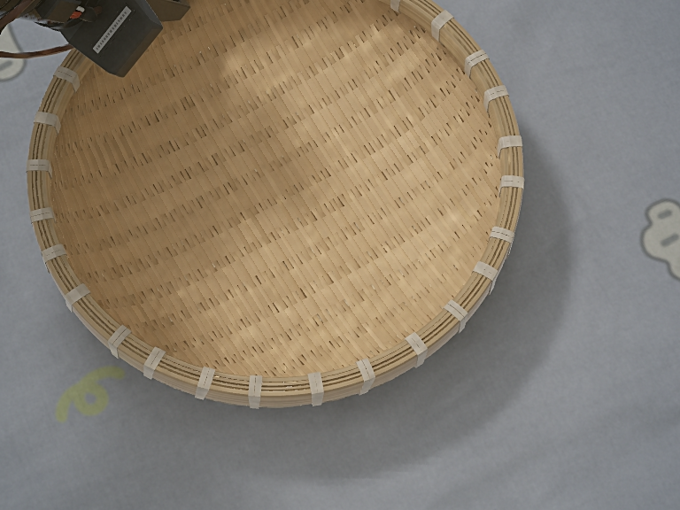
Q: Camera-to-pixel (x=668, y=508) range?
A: 1.090 m
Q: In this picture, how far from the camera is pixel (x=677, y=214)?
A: 1.173 m
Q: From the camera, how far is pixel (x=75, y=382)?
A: 1.135 m
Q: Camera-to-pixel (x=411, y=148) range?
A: 1.188 m
